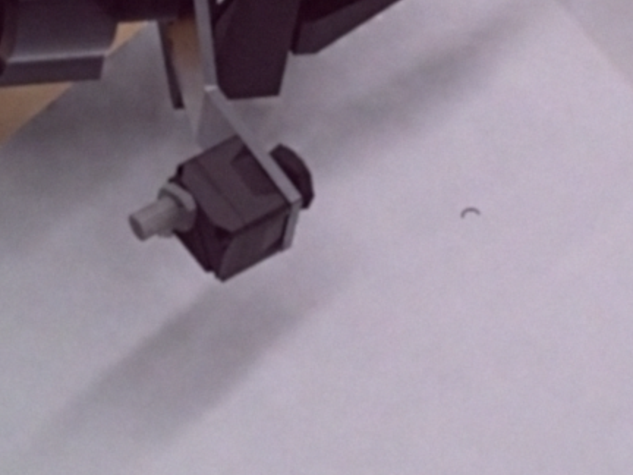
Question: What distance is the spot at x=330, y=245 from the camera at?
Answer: About 1.41 metres.

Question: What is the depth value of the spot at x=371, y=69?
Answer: That's 1.45 metres.

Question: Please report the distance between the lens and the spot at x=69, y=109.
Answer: Roughly 1.45 metres from the viewpoint.

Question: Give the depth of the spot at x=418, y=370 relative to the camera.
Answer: 1.38 metres from the camera.

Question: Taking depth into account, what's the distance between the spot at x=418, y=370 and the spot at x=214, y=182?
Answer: Looks like 0.08 metres.

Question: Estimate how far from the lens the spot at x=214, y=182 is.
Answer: The camera is 1.33 metres from the spot at x=214, y=182.

